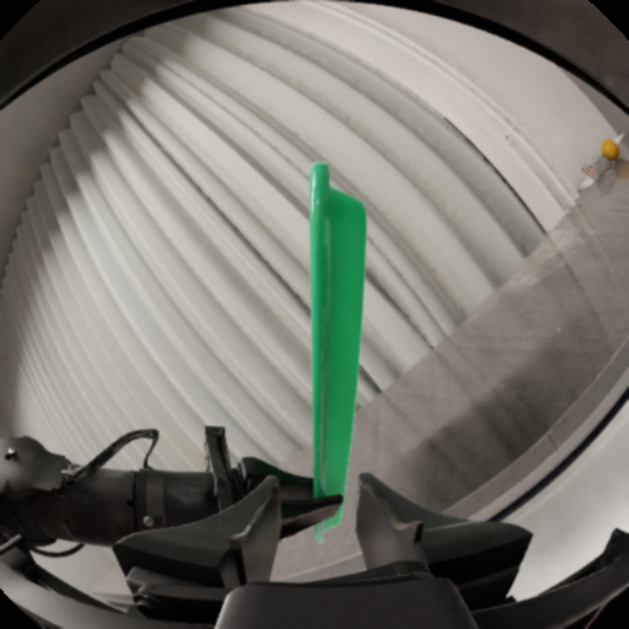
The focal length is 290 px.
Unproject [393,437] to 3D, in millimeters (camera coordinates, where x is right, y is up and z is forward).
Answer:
(168, -262, 556)

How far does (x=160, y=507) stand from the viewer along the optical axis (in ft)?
0.40

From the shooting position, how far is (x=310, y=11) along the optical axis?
0.76 meters

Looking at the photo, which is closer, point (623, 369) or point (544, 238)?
point (623, 369)

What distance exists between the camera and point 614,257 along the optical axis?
0.31 meters

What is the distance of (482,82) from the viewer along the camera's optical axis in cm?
69.0

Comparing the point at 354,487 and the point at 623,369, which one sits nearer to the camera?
the point at 623,369

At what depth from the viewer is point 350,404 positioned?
163mm

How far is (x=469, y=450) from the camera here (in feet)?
1.11

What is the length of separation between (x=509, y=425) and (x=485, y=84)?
1.14 metres

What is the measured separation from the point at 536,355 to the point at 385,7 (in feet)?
4.69

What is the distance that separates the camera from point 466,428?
0.39 metres

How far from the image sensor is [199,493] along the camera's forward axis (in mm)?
138

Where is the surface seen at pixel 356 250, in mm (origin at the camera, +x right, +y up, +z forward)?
(19, 29, 127)

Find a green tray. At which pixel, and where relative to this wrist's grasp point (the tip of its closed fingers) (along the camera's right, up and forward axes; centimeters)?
[331, 318], offset (0.6, 6.8, 3.7)

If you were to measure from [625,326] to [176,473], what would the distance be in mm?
512

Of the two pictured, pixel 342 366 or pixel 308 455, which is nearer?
pixel 342 366

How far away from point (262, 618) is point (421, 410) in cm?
62.5
